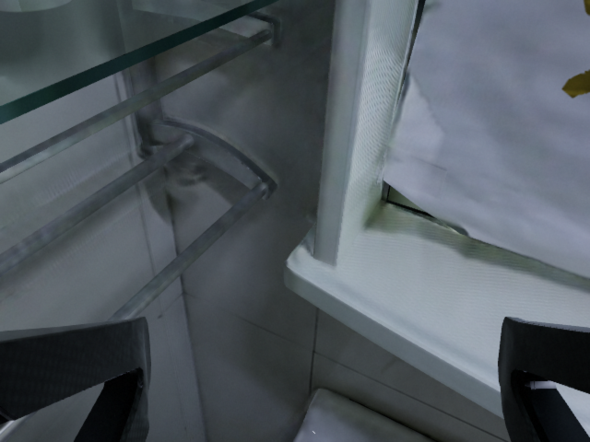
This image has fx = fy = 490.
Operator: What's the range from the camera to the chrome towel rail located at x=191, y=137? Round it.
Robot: 43 centimetres
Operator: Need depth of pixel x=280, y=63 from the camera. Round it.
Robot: 37 centimetres
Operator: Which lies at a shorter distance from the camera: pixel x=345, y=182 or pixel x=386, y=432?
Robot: pixel x=345, y=182
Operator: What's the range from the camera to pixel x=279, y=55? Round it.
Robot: 37 centimetres
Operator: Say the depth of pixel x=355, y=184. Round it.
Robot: 31 centimetres
